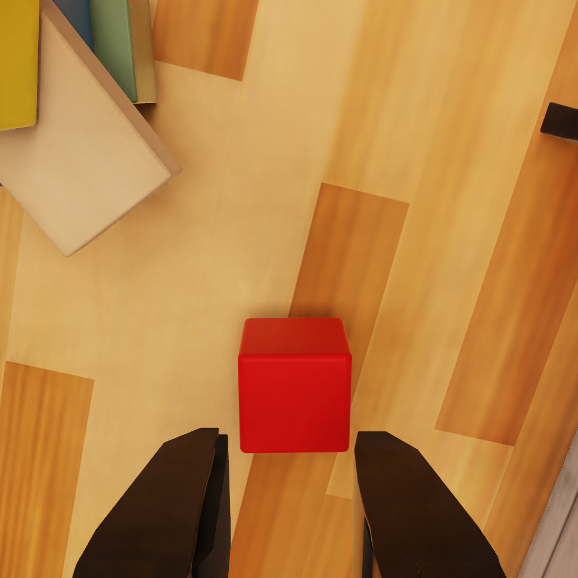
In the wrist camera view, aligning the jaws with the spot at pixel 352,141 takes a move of 0.02 meters right and 0.06 meters up.
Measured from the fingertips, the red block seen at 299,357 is 0.05 meters away.
